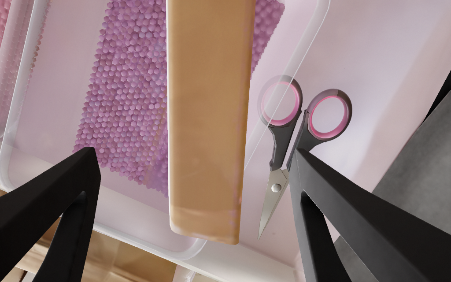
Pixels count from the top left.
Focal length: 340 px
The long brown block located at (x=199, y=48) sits 45mm from the gripper's fingertips.
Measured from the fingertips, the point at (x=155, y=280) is 138mm away.
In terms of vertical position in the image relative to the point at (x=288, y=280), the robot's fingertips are further up.
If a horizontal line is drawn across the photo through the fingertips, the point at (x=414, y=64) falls above it.
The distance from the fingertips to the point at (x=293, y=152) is 122mm.
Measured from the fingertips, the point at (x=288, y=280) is 172mm away.
